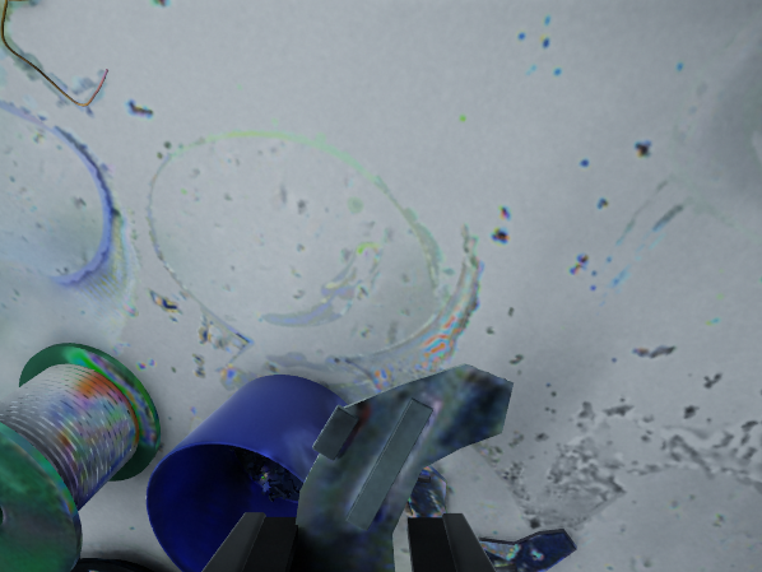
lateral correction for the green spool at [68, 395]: Left by 4.2 inches
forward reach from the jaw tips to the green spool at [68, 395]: 4.0 inches
